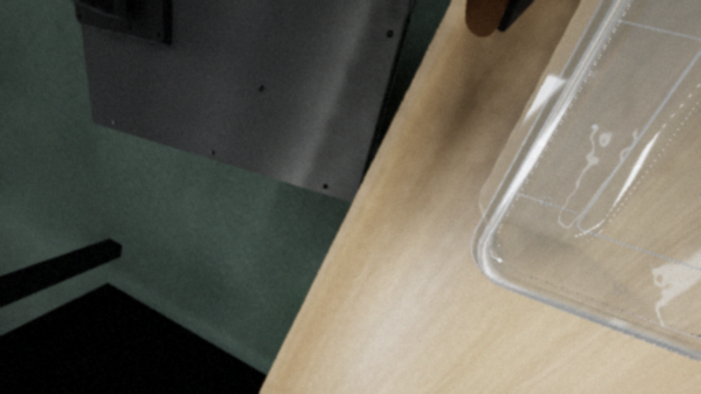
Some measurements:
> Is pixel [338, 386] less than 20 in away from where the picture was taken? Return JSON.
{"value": true}
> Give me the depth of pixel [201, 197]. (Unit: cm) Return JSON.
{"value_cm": 94.6}
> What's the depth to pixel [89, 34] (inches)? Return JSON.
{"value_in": 15.9}
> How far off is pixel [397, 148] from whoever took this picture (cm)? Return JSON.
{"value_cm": 14.7}
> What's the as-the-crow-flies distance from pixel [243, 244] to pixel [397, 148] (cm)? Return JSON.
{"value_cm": 100.8}
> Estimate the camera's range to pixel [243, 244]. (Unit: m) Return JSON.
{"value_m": 0.967}
